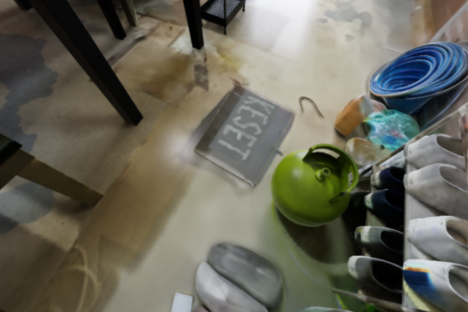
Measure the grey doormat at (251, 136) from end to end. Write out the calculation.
True size ≈ 33.0 cm
Edges: (215, 114), (273, 150)
Size in pixels = sqrt((273 - 215)^2 + (150 - 114)^2) = 68 px
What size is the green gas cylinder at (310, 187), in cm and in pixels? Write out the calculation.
True size ≈ 29.5 cm
Edges: (295, 223), (330, 144)
Size in pixels = sqrt((330 - 295)^2 + (223 - 144)^2) = 86 px
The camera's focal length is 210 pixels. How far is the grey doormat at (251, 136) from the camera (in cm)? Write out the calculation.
Distance from the camera = focal length * true size / size in pixels = 210 * 33.0 / 68 = 101.9 cm
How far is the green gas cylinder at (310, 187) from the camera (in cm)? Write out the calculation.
Distance from the camera = focal length * true size / size in pixels = 210 * 29.5 / 86 = 72.0 cm
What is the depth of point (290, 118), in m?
1.086
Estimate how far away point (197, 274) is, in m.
0.703
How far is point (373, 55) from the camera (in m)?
1.421
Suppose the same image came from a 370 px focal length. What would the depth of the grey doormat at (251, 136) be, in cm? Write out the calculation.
Distance from the camera = focal length * true size / size in pixels = 370 * 33.0 / 68 = 179.6 cm
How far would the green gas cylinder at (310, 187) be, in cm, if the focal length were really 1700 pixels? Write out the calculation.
Distance from the camera = focal length * true size / size in pixels = 1700 * 29.5 / 86 = 583.1 cm
